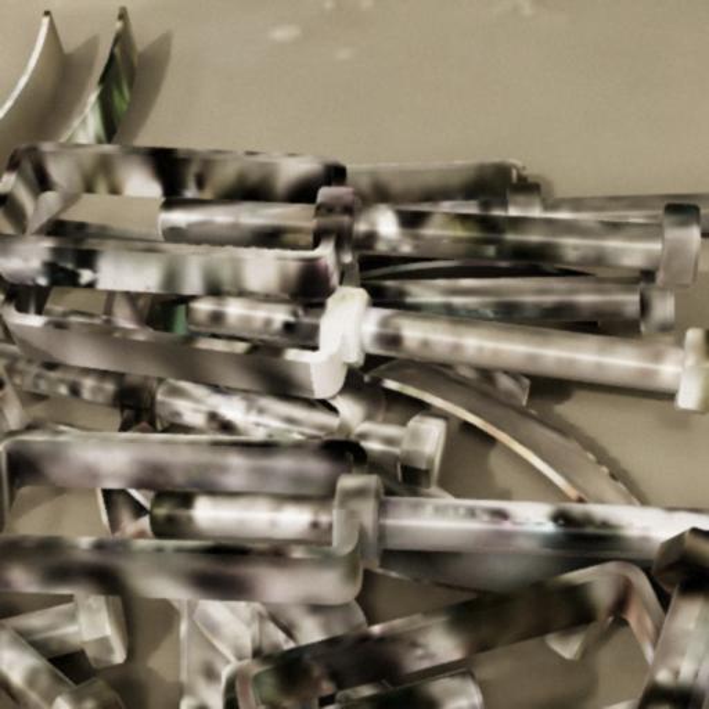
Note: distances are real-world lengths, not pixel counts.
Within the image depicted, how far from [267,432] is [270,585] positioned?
2.26 inches

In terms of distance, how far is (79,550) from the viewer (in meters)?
0.241

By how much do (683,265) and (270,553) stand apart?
0.099 meters

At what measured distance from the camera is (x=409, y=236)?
0.906 feet

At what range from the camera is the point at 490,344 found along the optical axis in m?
0.276

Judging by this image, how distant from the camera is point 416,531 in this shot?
245 mm

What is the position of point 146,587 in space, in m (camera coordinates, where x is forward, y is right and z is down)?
(0.246, -0.038, 0.042)

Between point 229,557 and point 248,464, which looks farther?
point 248,464

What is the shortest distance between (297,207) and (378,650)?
0.311 feet

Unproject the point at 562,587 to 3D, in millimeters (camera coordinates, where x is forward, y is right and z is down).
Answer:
(236, 36, 40)

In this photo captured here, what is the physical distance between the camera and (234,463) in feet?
0.857

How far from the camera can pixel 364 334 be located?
0.281m

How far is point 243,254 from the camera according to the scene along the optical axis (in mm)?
272

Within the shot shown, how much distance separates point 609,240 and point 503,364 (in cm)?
3.3

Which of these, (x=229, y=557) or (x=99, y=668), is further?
(x=99, y=668)

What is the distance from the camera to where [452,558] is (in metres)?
0.271

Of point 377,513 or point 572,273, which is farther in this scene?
point 572,273
